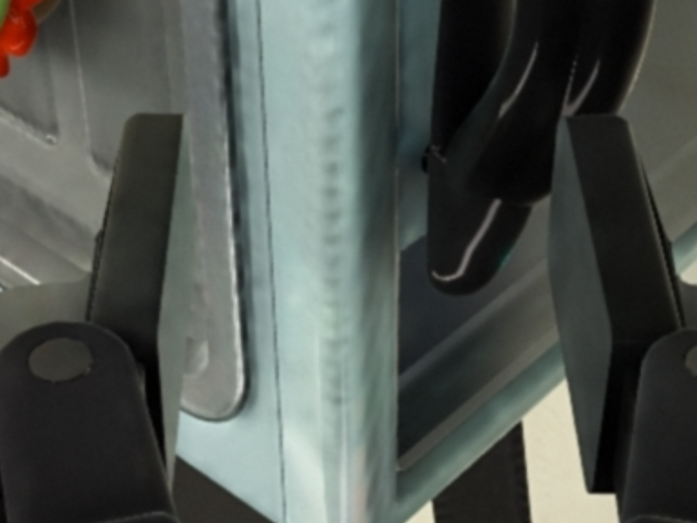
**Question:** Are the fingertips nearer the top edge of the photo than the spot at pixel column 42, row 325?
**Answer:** Yes

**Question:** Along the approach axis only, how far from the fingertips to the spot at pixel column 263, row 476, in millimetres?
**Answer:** Around 77 mm

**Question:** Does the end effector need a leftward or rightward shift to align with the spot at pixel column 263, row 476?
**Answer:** Left

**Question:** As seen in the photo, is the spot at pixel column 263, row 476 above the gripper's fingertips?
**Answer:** No

